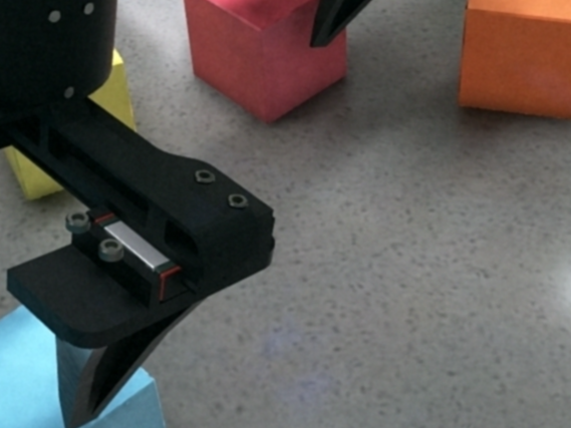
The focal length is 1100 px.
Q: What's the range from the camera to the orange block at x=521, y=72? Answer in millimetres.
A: 510 mm
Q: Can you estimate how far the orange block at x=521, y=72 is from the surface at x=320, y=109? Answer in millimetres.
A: 98 mm
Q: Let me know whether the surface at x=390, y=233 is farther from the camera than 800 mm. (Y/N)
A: N
